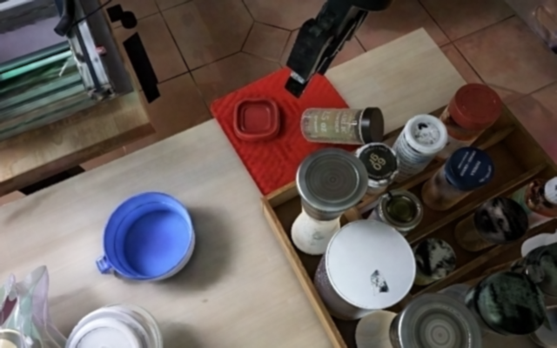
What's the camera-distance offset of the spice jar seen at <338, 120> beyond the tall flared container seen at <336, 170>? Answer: 15.9 centimetres.
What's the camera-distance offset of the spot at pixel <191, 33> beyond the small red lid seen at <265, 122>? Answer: 120.1 centimetres.
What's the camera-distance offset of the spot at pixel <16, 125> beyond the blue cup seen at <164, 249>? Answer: 11.0 centimetres.
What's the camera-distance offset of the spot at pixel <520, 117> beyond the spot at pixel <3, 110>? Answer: 101.1 centimetres.
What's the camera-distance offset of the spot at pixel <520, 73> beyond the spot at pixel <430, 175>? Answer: 116.6 centimetres.
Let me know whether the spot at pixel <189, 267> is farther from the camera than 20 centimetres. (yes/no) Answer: Yes.
